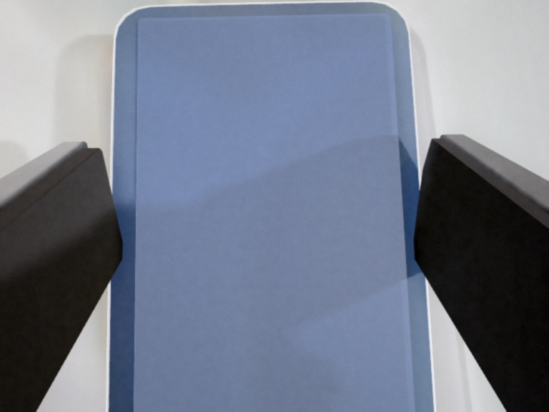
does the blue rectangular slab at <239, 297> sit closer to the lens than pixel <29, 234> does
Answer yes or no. No.
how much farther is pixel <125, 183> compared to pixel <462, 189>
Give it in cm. Around 2.1 cm.
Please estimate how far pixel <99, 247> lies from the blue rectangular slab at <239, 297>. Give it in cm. Around 2.7 cm.
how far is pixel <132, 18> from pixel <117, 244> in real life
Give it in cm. Around 4.8 cm.
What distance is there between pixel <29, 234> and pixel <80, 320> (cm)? Around 1.8 cm.
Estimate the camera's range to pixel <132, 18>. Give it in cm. Around 8.1 cm.
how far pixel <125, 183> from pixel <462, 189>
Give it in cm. Around 6.1 cm.
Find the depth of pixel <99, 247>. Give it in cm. Around 6.6 cm.
